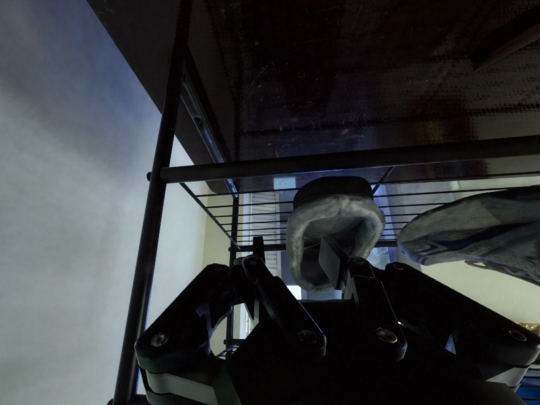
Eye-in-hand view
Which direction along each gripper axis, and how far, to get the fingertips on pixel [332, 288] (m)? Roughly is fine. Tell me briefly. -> Go 0.07 m right, 0.09 m down and 0.08 m forward.
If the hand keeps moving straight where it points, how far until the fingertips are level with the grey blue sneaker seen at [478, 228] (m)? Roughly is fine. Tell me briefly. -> 0.04 m forward.
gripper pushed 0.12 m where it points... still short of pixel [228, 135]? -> yep
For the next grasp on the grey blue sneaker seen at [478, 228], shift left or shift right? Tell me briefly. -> Pretty sure it's right.
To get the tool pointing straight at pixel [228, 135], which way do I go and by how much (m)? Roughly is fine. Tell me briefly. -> Just 0.06 m left and 0.08 m up.
